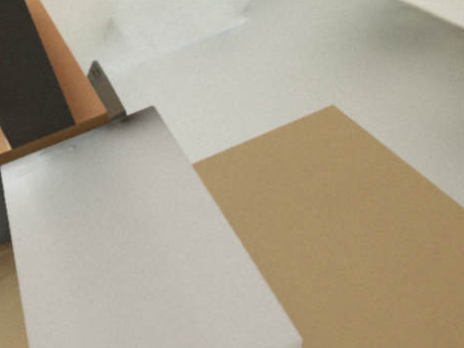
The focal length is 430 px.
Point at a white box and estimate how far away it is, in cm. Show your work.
Position in the image: (162, 316)
Edges: (27, 333), (244, 246)
Size in pixels = √((244 − 27)² + (333 − 246)²) = 234 px
Actual size ≈ 16.0 cm
Depth = focal length × actual size ÷ size in pixels = 430 × 16.0 ÷ 234 = 29.4 cm
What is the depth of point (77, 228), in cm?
34.0
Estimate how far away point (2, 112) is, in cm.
36.6
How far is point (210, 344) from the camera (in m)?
0.263
